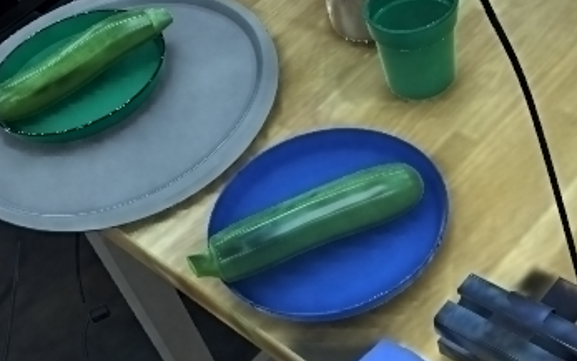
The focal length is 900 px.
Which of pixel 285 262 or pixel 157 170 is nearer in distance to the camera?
pixel 285 262

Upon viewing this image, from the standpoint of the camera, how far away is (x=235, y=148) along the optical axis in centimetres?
77.0

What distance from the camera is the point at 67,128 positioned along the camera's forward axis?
0.850 m

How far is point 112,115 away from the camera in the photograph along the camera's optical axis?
0.822 metres

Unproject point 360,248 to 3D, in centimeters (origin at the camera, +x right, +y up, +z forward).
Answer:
(5.3, -5.1, 67.4)

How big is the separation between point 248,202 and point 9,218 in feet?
0.700

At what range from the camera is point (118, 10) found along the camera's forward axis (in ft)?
3.064

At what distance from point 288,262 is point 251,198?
0.253ft

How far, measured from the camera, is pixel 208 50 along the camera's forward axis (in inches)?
34.90

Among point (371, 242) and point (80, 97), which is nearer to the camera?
point (371, 242)

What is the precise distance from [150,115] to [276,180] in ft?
0.540

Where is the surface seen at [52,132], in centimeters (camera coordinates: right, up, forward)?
(-22.3, 4.6, 85.2)

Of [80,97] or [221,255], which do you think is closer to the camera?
[221,255]

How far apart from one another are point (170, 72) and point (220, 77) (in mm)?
56

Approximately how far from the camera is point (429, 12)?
774mm

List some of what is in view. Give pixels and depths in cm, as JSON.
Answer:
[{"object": "green cup", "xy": [426, 57], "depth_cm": 73.1}]

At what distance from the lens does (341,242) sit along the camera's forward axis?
0.683 m

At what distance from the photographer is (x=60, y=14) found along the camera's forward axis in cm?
98.0
